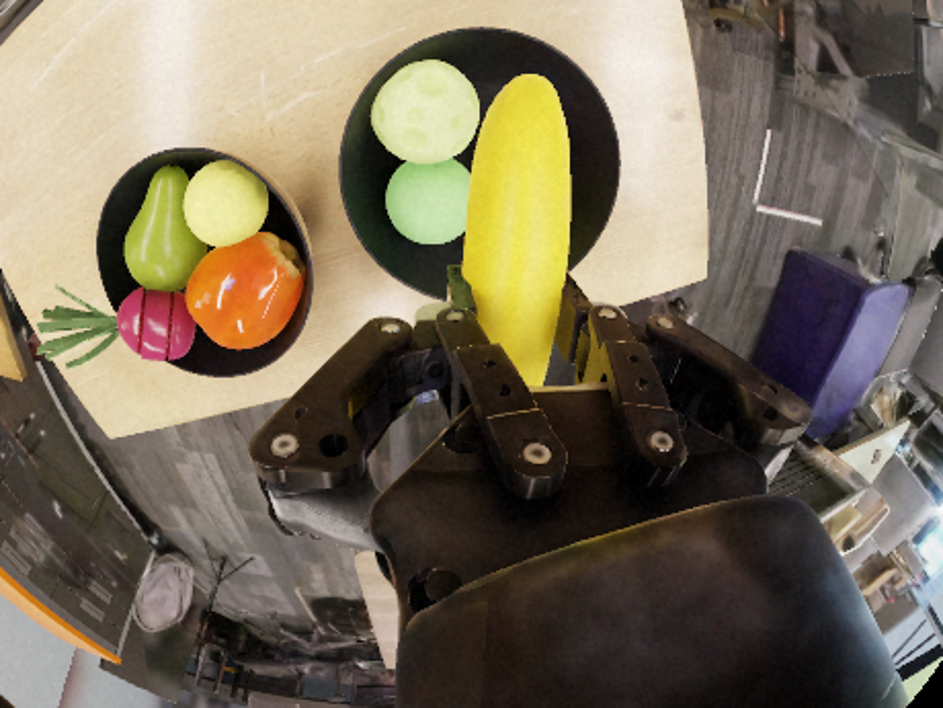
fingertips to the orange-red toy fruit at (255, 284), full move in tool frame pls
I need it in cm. left: 14 centimetres / down: 3 centimetres / forward: 8 centimetres
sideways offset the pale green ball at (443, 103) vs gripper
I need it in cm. left: 2 centimetres
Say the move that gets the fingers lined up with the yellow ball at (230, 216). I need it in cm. left: 15 centimetres / up: 1 centimetre
